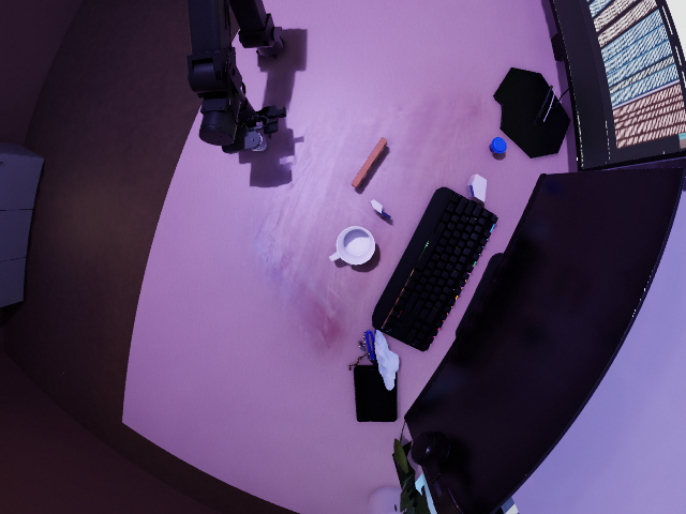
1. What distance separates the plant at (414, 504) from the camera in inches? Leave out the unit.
24.7
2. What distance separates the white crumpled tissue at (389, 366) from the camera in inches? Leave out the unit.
29.0
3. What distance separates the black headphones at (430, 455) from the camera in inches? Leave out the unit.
18.5
